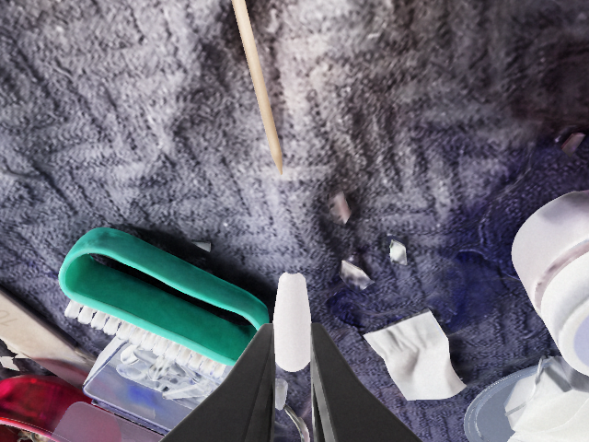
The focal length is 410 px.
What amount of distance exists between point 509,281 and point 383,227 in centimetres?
6.1

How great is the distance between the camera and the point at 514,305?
189mm

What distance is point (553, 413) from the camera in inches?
7.94

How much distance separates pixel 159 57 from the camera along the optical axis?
5.27 inches

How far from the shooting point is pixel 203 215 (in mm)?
173

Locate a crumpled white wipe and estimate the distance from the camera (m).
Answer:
[403, 355], 0.210 m

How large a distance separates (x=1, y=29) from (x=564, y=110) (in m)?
0.184

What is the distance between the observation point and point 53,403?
0.224 metres

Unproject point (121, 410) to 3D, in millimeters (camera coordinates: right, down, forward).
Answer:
(-93, 101, 219)

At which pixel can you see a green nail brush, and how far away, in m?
[115,244], 0.166 m

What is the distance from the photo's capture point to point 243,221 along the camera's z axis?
0.172 m

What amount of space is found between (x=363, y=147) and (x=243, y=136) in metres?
0.043

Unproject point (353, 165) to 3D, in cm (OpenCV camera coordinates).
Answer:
(2.1, -2.0, 15.1)

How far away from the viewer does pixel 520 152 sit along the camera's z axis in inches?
5.66

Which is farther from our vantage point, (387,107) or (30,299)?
(30,299)

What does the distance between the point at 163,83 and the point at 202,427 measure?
11.1 centimetres

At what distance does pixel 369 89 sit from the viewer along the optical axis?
13.5 cm

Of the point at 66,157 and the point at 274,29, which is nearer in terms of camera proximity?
the point at 274,29

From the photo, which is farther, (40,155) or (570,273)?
(40,155)
